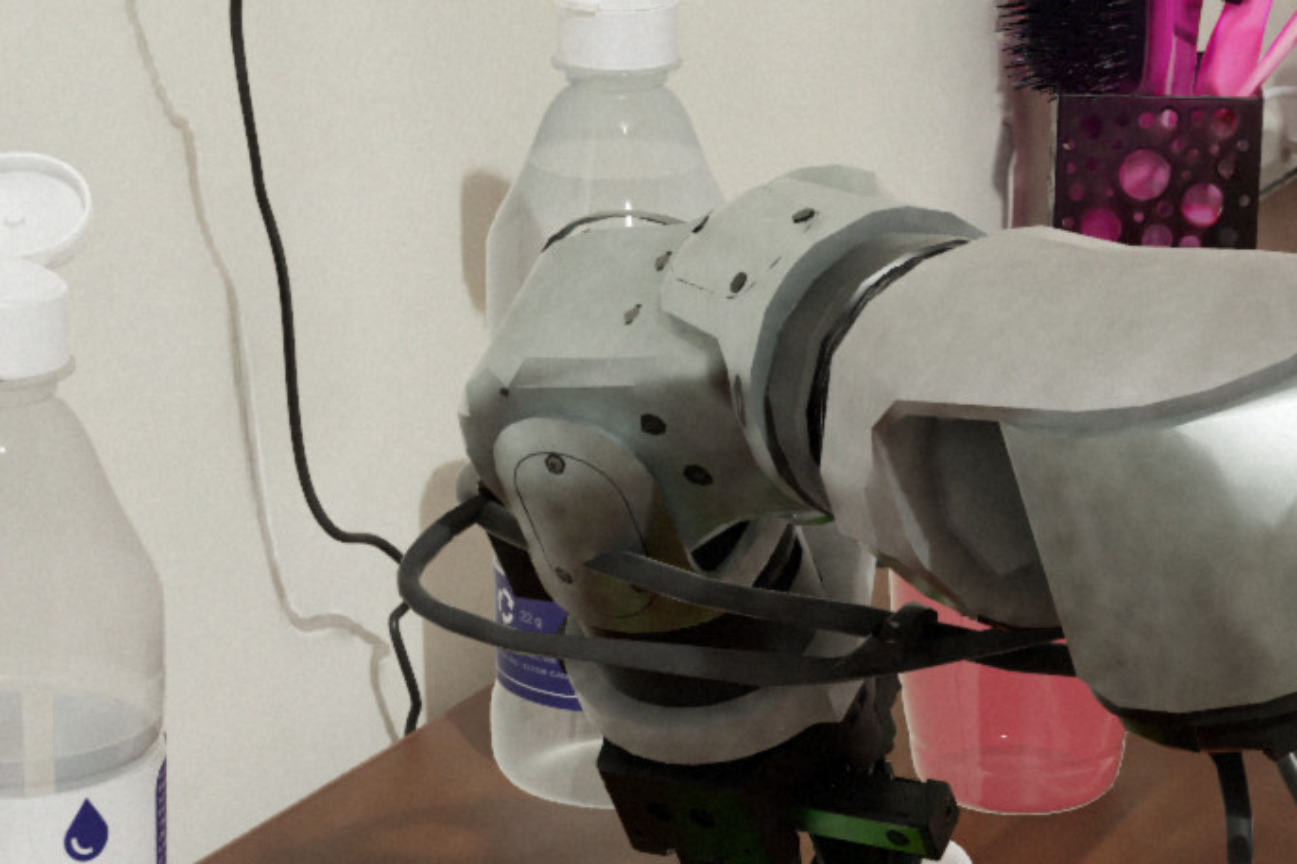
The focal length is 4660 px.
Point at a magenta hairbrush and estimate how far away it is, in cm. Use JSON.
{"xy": [1074, 38], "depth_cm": 156.8}
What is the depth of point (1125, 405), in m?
0.726
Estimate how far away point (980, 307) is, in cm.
76.7
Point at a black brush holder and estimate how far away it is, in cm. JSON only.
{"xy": [1235, 224], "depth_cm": 157.8}
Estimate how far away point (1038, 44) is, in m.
1.584
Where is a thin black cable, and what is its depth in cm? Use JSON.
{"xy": [263, 207], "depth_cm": 115.1}
